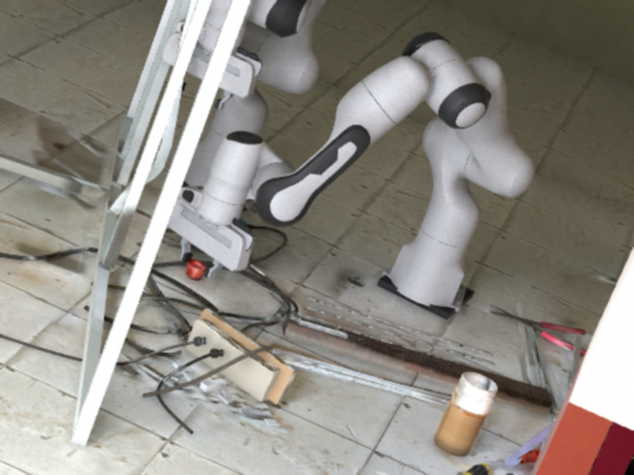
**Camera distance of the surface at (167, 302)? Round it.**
It's about 4.0m away.

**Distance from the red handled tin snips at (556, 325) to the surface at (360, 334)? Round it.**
Straight line: 0.6m.

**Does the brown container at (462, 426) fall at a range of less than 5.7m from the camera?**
yes

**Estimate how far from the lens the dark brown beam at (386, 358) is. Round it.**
About 4.1m.

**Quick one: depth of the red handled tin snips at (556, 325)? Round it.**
The red handled tin snips at (556, 325) sits about 4.6m away.

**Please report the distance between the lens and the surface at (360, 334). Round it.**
Looks like 4.2m.

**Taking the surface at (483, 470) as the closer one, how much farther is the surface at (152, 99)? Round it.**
I'd say 0.6m.

